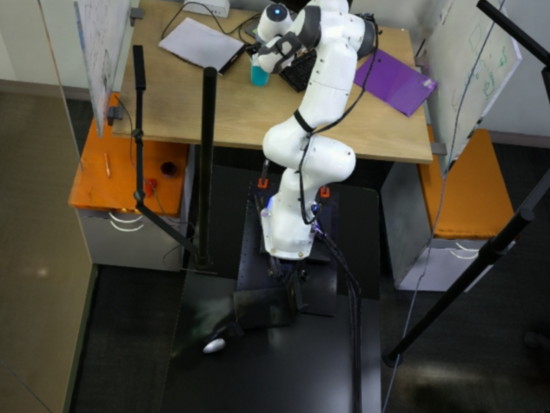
Prompt: Which is more close to camera, the black slab seen at <273, 307> or point <526, 325>?
Response: The black slab seen at <273, 307>, I think.

Prompt: Can you tell how far point <411, 407> is from the camera? I need it in m.
Response: Its depth is about 2.3 meters.

Prompt: What depth does the camera see point <356, 84> at? I need it in m.
Response: Somewhere near 2.3 meters.

Prompt: What depth does the camera see point <102, 37> at? I need it in m.
Response: 1.9 meters.

